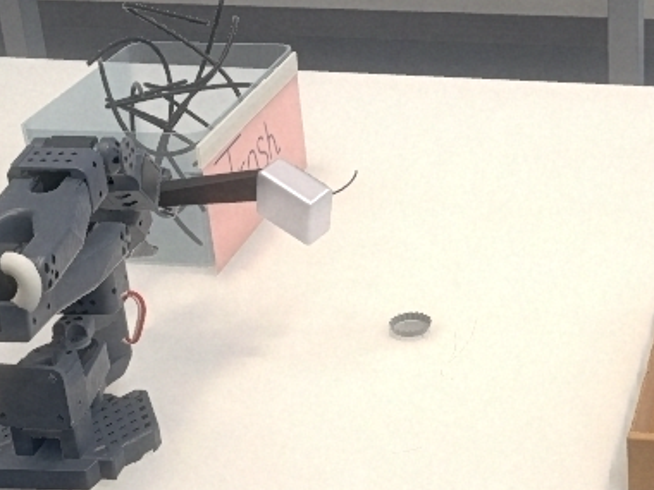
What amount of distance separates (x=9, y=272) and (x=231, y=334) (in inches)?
11.14

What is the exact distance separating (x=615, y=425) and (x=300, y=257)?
0.359 metres

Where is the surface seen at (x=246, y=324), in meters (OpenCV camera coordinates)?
(-0.059, 0.058, 1.127)

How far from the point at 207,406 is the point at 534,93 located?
0.650 m

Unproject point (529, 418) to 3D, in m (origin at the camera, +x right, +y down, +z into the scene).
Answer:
(0.130, 0.112, 0.968)

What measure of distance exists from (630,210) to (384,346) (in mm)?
295

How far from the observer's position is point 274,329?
3.659 feet

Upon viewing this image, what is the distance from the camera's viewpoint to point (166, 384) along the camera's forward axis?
1055 mm

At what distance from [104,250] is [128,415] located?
11.5 centimetres

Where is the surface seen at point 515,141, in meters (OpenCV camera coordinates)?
(0.176, -0.097, 1.421)

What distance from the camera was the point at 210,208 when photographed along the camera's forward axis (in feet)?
3.889

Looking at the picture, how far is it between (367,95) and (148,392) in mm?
613

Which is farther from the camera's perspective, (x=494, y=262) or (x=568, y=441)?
(x=494, y=262)

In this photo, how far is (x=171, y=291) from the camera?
3.903ft

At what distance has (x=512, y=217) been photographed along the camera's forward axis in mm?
1262

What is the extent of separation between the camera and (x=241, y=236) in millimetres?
1250

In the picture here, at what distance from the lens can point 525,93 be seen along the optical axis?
5.062ft

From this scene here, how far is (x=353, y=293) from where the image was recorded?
1158 mm

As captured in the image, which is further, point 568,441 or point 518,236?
point 518,236

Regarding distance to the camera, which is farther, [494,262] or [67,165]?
[494,262]

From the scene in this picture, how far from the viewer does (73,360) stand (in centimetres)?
94.6
